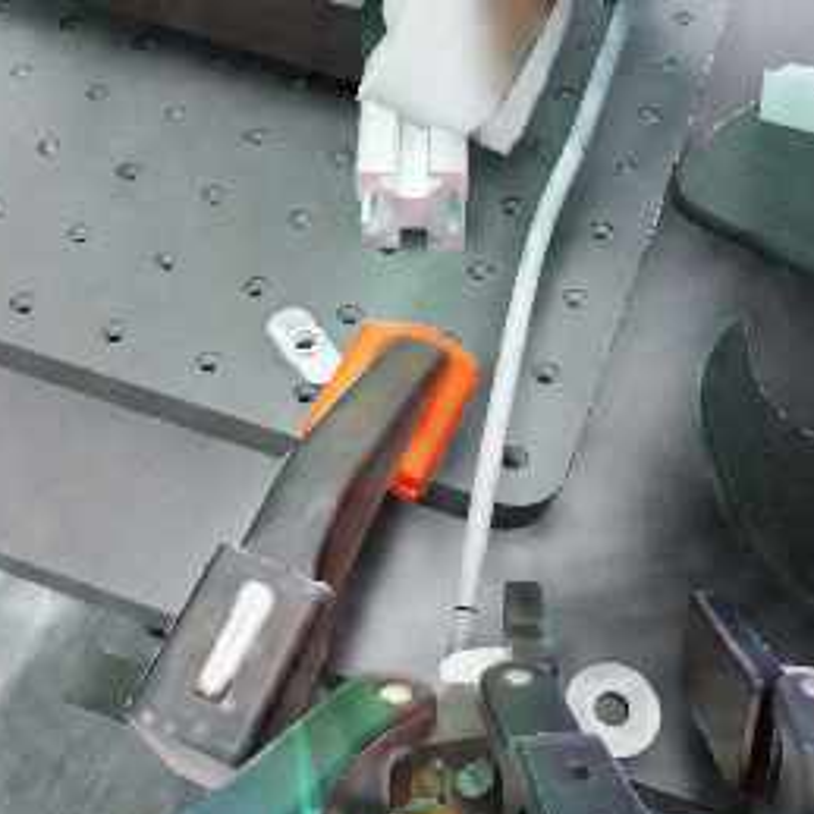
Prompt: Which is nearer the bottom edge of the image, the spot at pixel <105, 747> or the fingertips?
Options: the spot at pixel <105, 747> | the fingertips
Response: the spot at pixel <105, 747>

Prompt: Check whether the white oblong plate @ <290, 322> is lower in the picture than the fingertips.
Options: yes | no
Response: no

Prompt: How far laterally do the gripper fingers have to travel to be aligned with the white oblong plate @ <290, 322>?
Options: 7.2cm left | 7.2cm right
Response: 7.2cm left

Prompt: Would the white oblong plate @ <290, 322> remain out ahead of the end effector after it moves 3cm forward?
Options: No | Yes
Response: Yes

